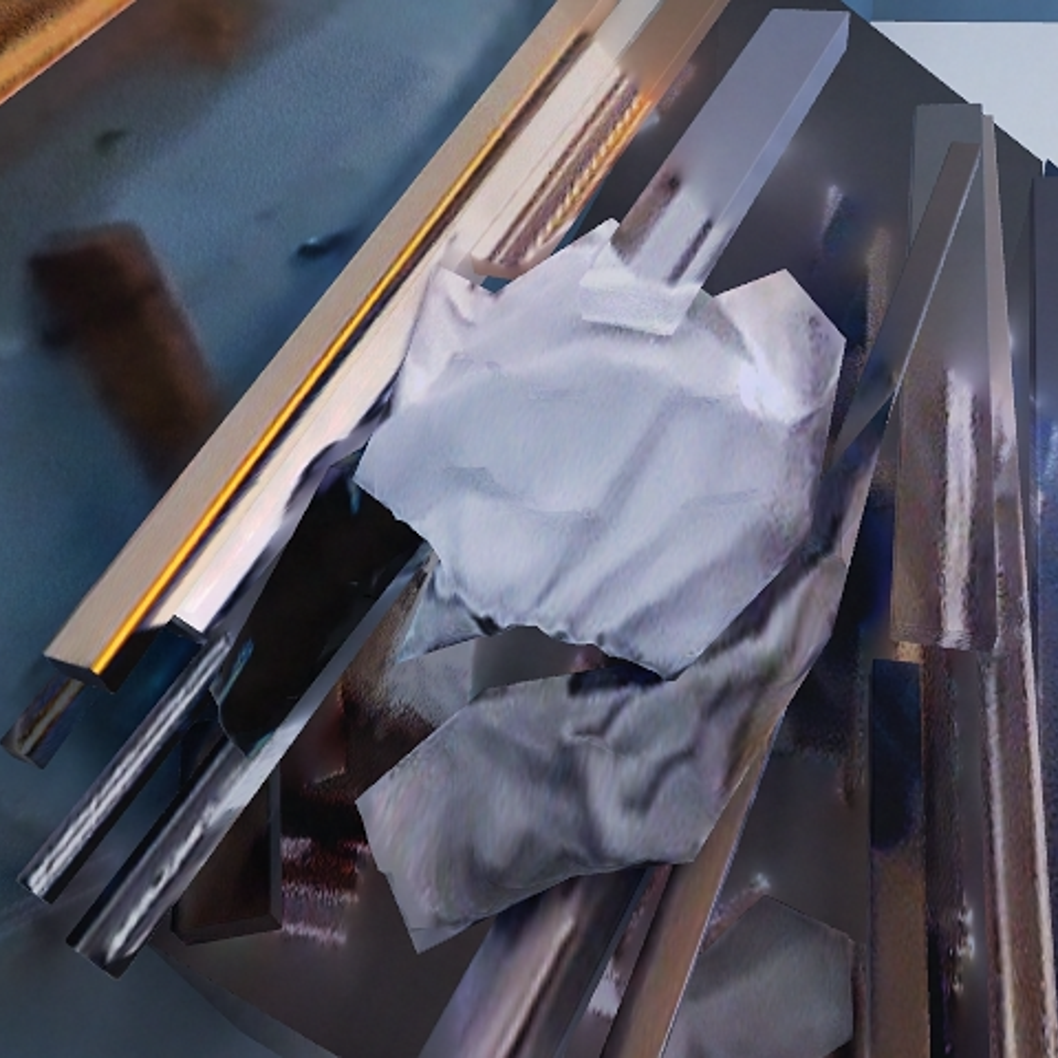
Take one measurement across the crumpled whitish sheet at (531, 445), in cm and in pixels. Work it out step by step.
Actual size ≈ 25.9 cm
Edge pixels: (379, 417), (815, 498)
Size in the image = √((815 - 379)² + (498 - 417)²) = 443 px
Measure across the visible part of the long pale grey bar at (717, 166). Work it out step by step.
Actual size ≈ 6.4 cm
Edge pixels: (679, 143), (758, 191)
Size in the image = √((758 - 679)² + (191 - 143)²) = 92 px
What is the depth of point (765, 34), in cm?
80.8
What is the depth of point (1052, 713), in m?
0.77
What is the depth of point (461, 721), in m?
0.55
